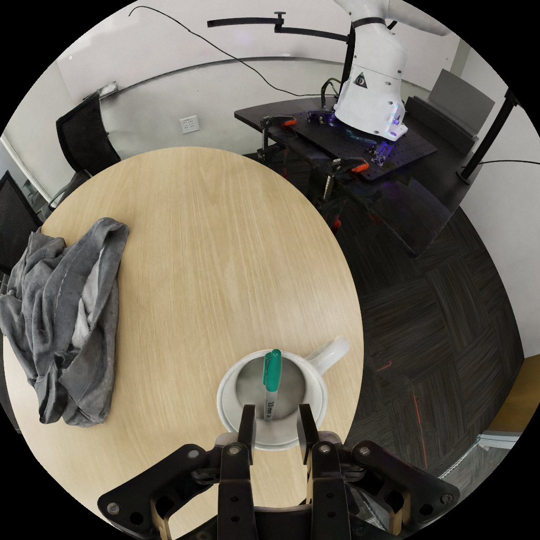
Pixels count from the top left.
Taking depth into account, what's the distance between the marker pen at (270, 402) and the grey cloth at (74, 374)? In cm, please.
roughly 26.4 cm

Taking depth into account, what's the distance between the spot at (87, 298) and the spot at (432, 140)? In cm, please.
roughly 108.8 cm

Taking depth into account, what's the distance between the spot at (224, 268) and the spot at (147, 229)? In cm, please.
roughly 18.0 cm

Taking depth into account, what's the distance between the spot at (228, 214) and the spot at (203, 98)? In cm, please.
roughly 121.1 cm

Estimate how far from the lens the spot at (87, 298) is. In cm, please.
roughly 25.8 cm

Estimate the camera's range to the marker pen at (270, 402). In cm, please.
roughly 17.2 cm

